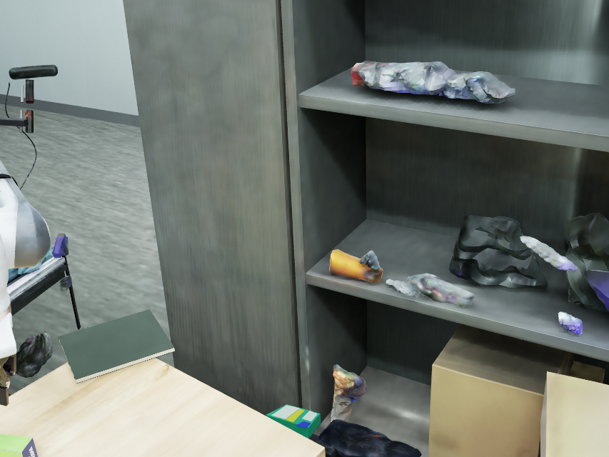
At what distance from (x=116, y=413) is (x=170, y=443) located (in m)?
0.139

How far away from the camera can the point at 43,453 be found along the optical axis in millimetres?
1210

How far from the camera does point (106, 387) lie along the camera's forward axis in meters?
1.361

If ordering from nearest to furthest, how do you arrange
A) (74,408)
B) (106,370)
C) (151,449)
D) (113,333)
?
(151,449)
(74,408)
(106,370)
(113,333)

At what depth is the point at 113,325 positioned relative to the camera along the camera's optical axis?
1530 mm

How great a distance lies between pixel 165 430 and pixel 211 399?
0.106 m

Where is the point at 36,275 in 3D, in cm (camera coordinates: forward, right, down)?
(186.0, -70.4, 12.3)

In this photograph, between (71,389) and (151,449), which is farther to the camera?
(71,389)

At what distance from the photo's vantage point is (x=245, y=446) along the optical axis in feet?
3.949

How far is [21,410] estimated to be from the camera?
1.312 meters

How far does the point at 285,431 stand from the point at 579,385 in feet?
1.649

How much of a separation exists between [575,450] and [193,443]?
24.30 inches

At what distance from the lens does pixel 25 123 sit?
1.870m

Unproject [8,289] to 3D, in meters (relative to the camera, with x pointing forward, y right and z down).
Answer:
(1.795, -0.748, 0.154)

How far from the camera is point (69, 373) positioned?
140.6cm

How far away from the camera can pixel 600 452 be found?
3.435 ft

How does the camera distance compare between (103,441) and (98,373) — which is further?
(98,373)
